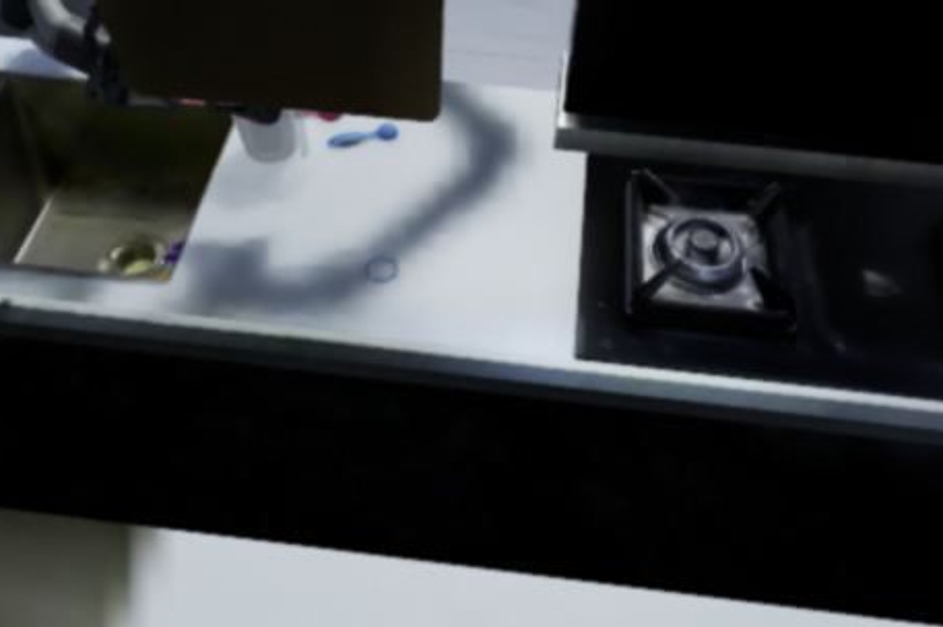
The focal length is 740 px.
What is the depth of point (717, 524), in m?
1.640
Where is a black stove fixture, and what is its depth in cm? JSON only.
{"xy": [636, 302], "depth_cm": 93.6}
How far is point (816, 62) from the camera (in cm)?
56.7
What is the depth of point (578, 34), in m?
0.572
